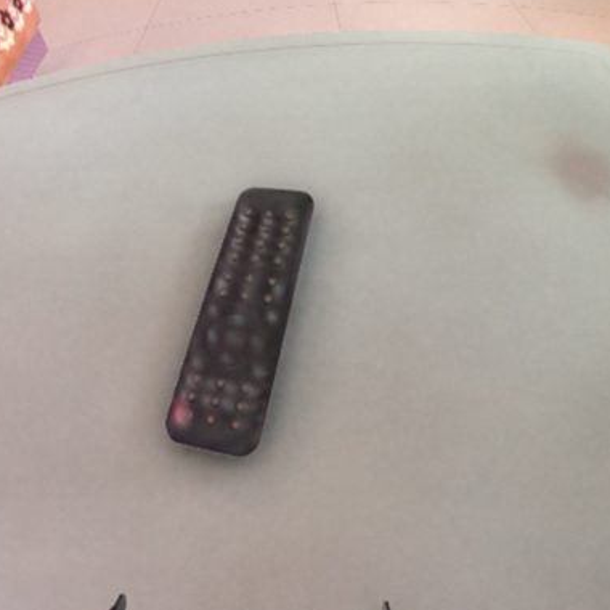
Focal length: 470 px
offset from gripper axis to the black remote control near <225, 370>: 2.0 cm to the left; 1.6 cm up.
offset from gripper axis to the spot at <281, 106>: 0.5 cm to the right; 15.5 cm up.
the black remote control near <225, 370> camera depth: 21.8 cm.
